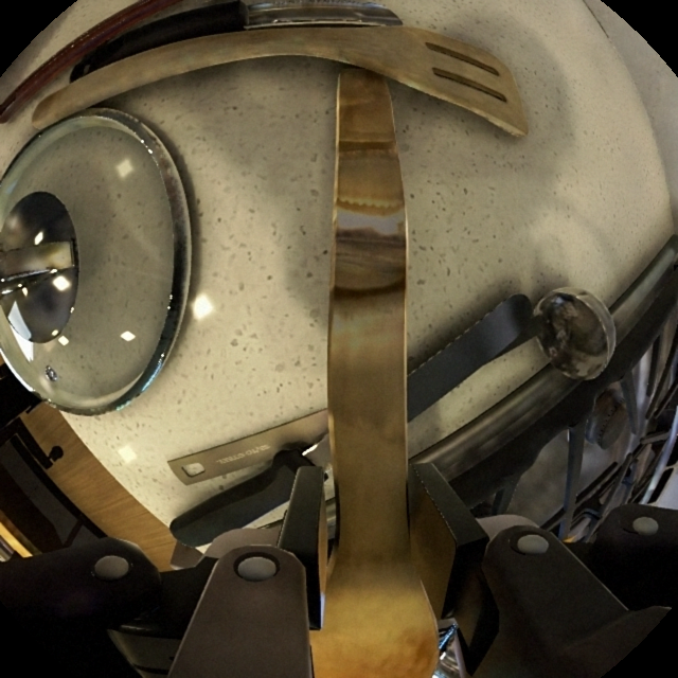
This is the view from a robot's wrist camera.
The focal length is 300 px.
The up/down offset of the metal ladle near (x=569, y=317) from the tool axis, in the gripper's own frame, is 61 millimeters up.
From the hand's current position, the slotted wooden turner near (x=389, y=57) is to the right.
The lateral offset of the metal ladle near (x=569, y=317) from the gripper fingertips is 144 millimeters right.
From the fingertips, the distance to the stove grates near (x=498, y=480) comes to 118 millimeters.
The sideways and vertical offset from the gripper's axis to the glass lid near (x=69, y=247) is 124 millimeters left and 83 millimeters up.
